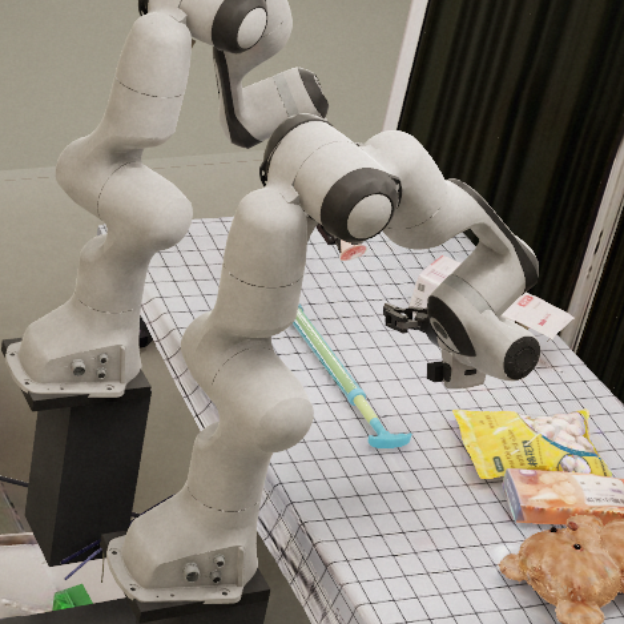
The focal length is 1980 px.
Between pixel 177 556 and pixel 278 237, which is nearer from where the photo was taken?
pixel 278 237

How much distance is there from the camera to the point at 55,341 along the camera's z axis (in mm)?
3185

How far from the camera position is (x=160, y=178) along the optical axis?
3060 mm

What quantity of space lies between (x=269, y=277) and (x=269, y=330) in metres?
0.088

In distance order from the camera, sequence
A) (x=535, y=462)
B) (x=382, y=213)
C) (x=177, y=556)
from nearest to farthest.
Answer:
(x=382, y=213) < (x=177, y=556) < (x=535, y=462)

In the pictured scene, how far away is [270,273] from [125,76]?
543 millimetres

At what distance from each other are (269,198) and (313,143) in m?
0.094

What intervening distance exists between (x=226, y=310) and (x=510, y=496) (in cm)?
75.0

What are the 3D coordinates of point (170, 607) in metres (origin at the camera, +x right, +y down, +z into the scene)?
(-0.201, 0.421, 2.828)

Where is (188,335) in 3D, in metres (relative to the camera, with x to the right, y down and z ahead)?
(-0.174, 0.034, 2.779)

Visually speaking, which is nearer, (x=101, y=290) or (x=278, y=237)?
(x=278, y=237)

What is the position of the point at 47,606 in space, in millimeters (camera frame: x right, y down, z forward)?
(-509, 565, 3808)

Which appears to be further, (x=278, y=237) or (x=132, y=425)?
(x=132, y=425)

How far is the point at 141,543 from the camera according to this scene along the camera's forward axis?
9.324ft

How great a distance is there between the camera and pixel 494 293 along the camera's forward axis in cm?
286.8

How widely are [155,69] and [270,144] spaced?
15.54 inches

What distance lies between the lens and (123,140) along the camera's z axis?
3014 mm

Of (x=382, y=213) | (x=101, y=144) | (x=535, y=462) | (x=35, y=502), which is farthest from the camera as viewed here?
(x=35, y=502)

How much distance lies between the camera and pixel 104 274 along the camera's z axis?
3.129m

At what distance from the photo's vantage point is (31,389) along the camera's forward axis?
3.187 metres

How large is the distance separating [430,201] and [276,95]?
0.741 meters

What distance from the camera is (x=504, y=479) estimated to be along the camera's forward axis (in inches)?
126.36

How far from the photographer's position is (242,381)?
2681 mm
